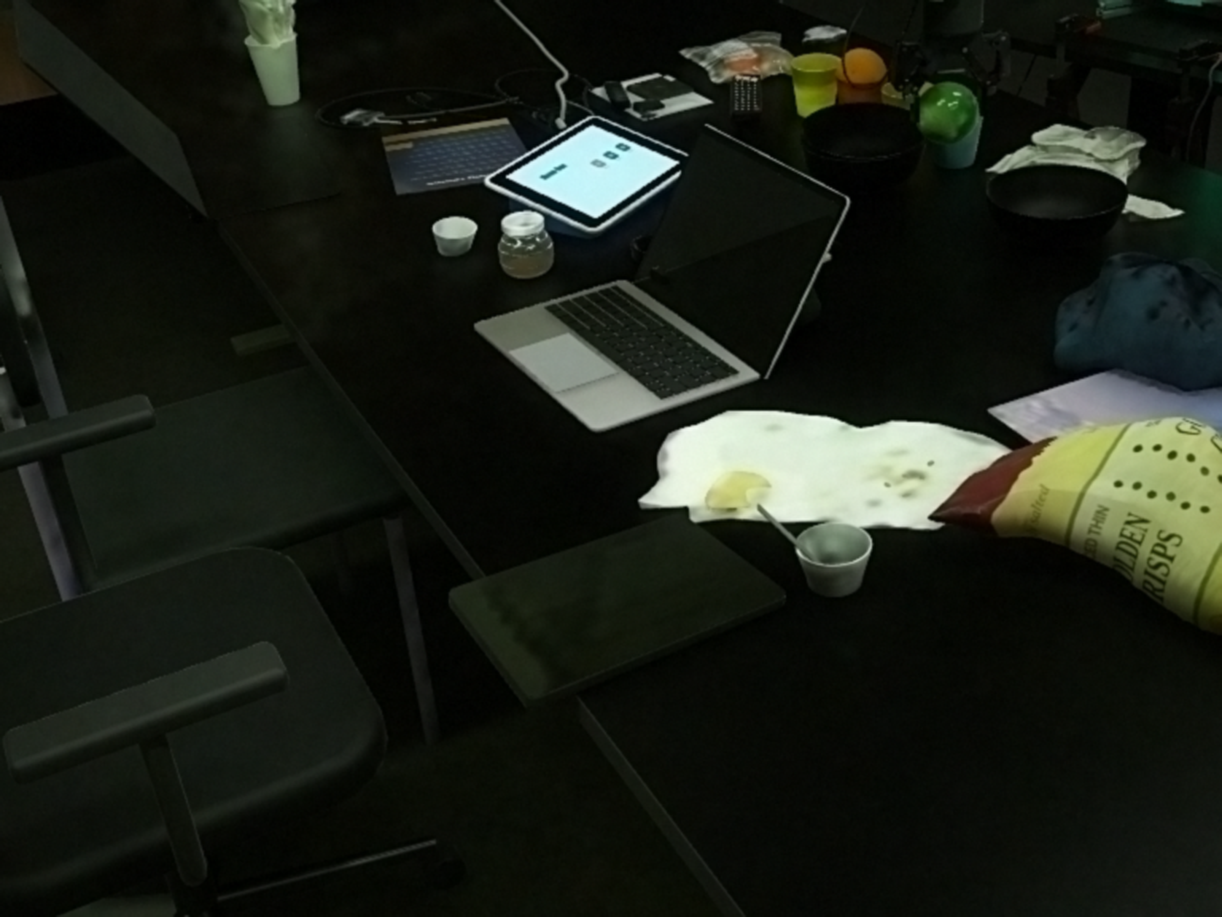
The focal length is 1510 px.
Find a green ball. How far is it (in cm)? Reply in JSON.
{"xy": [953, 121], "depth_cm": 190.5}
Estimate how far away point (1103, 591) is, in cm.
129.3
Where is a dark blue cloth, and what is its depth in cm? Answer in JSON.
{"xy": [1179, 306], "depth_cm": 152.3}
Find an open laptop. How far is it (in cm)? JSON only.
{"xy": [750, 268], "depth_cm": 170.0}
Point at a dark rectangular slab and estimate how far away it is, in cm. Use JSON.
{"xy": [672, 580], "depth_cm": 133.3}
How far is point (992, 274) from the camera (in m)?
1.830
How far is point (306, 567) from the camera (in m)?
2.692
